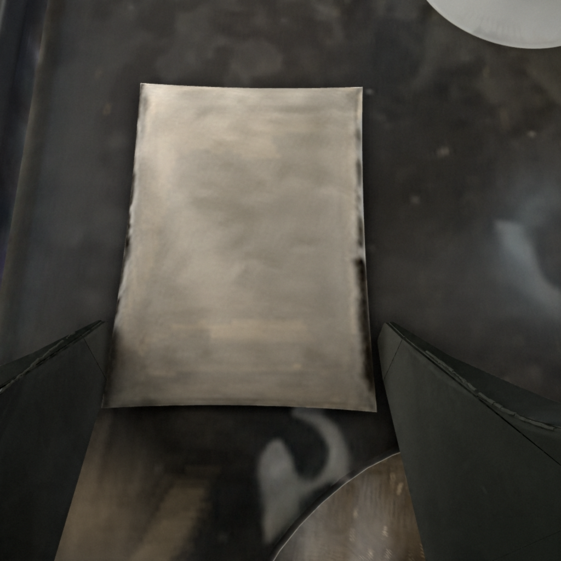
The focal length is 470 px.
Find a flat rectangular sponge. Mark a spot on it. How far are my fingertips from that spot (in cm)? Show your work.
Where the fingertips would meet: at (245, 317), depth ≈ 14.6 cm
Flat rectangular sponge: at (233, 178), depth ≈ 16.0 cm
Forward = object depth - fingertip depth = 16.0 - 14.6 = 1.4 cm
Right of the fingertips ≈ -0.5 cm
Down from the fingertips ≈ -4.6 cm
Distance = √(forward² + right² + down²) = √(1.4² + (-0.5)² + (-4.6)²) = 4.8 cm
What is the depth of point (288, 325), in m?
0.14
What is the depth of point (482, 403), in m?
0.09
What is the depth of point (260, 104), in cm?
17.1
